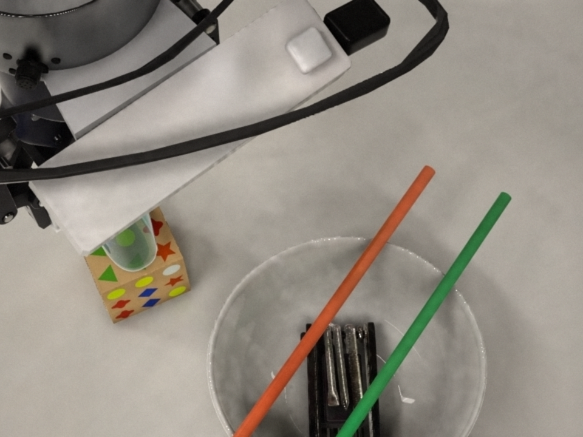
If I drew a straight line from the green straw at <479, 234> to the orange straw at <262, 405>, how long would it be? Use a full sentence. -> The 3D distance between the green straw at <479, 234> and the orange straw at <262, 405> comes to 0.158 m.
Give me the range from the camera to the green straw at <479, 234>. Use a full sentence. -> In this image, the depth of the green straw at <479, 234> is roughly 0.693 m.
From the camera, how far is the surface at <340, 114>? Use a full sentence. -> From the viewpoint of this photo, the surface at <340, 114> is 0.831 m away.
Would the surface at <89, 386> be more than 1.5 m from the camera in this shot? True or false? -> False.
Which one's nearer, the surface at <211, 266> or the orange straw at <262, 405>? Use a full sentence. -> The surface at <211, 266> and the orange straw at <262, 405> differ in depth, and the closer of them is the orange straw at <262, 405>.
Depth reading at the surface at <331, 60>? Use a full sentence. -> From where the picture was taken, the surface at <331, 60> is about 0.496 m away.
